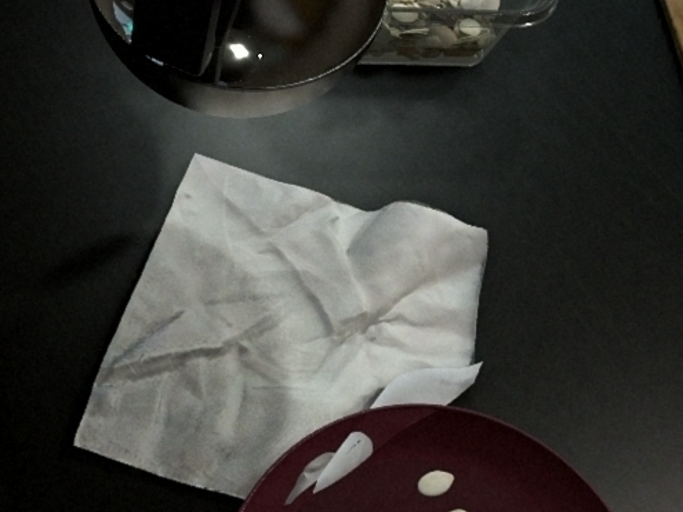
The white napkin near column 360, row 309 lies at roughly 23.3 in from the camera.
The white napkin near column 360, row 309 and point column 591, row 58 are 8.8 in apart.
The estimated distance from point column 610, row 411 to point column 490, row 112 is 6.9 in.
